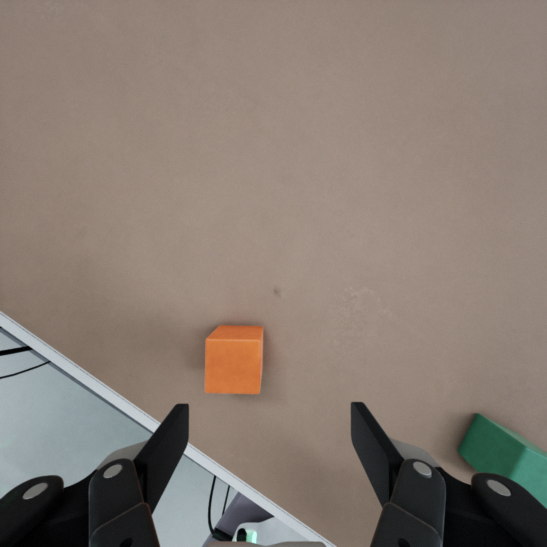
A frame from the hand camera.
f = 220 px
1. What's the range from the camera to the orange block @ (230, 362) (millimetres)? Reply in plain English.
Looking through the camera, the orange block @ (230, 362) is about 195 millimetres away.
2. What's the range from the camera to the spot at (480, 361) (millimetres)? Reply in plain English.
Looking through the camera, the spot at (480, 361) is about 245 millimetres away.
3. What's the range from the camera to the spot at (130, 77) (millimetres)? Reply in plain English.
Looking through the camera, the spot at (130, 77) is about 243 millimetres away.
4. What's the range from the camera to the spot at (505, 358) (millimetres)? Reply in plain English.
Looking through the camera, the spot at (505, 358) is about 245 millimetres away.
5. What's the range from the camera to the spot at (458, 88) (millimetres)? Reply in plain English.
Looking through the camera, the spot at (458, 88) is about 242 millimetres away.
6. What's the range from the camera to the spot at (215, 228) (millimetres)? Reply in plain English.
Looking through the camera, the spot at (215, 228) is about 244 millimetres away.
